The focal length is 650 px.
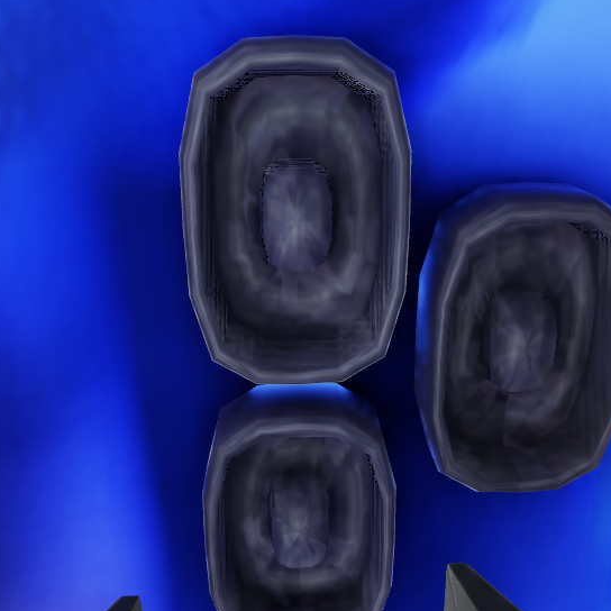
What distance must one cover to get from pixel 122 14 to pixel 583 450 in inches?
3.83

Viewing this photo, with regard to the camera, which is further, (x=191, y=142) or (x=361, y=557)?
(x=361, y=557)

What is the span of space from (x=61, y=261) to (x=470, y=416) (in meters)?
0.07

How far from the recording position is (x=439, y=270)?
9.5 cm

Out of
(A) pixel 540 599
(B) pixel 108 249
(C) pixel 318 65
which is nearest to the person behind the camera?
(C) pixel 318 65

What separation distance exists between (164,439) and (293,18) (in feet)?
0.24

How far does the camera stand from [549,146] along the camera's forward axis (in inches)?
3.94

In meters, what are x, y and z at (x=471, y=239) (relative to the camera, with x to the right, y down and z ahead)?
(0.023, -0.009, 0.091)

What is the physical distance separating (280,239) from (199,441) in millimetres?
43

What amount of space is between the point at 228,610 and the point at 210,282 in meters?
0.06

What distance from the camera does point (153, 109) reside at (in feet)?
0.32

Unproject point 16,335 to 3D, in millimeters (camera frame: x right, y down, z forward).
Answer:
(-47, 5, 108)

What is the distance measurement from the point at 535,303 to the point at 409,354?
2.3 cm

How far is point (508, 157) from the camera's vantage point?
0.330 feet

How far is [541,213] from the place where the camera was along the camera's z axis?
90mm

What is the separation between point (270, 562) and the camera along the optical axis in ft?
0.40

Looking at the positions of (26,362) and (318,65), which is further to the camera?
(26,362)

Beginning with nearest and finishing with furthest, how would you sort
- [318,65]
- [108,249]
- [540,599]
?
1. [318,65]
2. [108,249]
3. [540,599]

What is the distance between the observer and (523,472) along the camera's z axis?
107mm

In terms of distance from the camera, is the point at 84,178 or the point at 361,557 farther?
the point at 361,557

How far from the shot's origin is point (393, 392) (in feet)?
0.37

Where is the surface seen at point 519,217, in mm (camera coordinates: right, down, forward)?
(30, -12, 90)

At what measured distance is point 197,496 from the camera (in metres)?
0.12
